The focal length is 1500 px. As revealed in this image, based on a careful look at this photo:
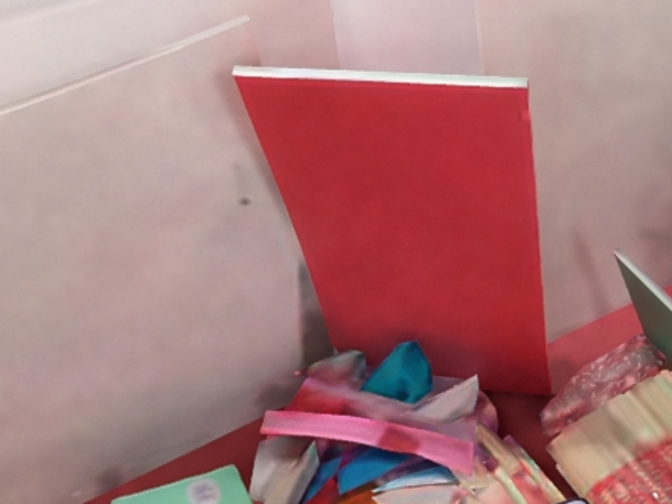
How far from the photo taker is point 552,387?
1115 millimetres

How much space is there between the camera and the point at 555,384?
111.7 cm

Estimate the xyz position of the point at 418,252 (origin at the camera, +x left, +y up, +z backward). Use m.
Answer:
(-0.051, 0.000, -0.934)

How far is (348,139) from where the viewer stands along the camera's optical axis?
819 millimetres

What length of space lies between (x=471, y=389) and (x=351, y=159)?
0.260m

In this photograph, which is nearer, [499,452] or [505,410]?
[499,452]

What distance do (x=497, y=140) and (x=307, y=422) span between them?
0.299 m

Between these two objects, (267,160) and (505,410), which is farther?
(505,410)

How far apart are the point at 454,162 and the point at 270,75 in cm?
11.9

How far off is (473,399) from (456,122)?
30.5 cm

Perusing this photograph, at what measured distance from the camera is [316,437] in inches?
41.80

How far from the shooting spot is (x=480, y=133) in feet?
2.602

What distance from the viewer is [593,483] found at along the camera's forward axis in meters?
0.978

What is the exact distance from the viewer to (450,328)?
40.55 inches

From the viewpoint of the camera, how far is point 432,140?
807 millimetres

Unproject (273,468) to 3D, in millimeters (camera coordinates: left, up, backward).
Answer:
(43, -148, -1027)

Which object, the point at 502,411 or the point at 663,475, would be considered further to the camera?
the point at 502,411
